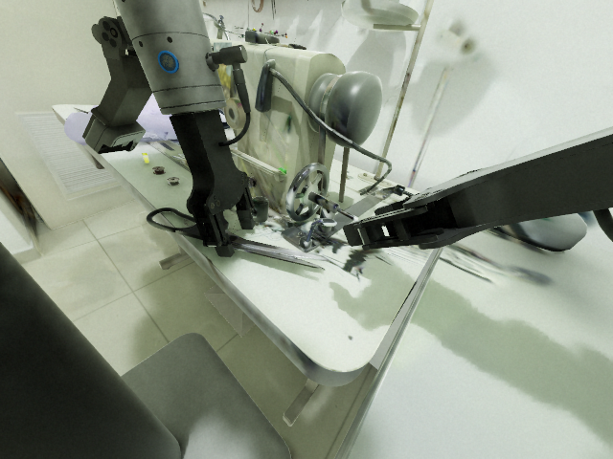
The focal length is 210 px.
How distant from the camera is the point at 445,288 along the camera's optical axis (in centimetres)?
24.5

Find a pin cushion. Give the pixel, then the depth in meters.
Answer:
(259, 36), 0.287 meters

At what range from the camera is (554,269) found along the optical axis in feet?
1.023

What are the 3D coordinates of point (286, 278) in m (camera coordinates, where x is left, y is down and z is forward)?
(0.023, 0.058, 0.252)

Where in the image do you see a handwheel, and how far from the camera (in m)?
[344, 102], 0.236 m

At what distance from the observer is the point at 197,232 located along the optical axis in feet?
0.875

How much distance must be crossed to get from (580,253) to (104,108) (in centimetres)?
69.6

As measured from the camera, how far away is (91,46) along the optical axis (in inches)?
45.71

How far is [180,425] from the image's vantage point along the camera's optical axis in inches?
19.88

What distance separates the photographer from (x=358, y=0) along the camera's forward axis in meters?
0.366

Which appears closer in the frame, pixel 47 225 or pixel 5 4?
pixel 5 4

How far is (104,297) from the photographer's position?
3.281ft

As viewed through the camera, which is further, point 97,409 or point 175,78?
point 97,409

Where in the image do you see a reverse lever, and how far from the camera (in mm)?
(265,166), 299 mm

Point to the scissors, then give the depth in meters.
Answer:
(254, 248), 0.251 meters

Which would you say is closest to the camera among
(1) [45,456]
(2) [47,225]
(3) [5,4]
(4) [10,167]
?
(1) [45,456]

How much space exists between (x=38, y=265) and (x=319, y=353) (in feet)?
5.392

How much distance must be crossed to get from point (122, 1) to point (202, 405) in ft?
2.405

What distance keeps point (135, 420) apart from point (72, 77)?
1.713 m

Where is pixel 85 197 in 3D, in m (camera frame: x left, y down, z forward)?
(1.427, -0.207, 1.373)

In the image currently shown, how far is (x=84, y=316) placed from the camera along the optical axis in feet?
3.015
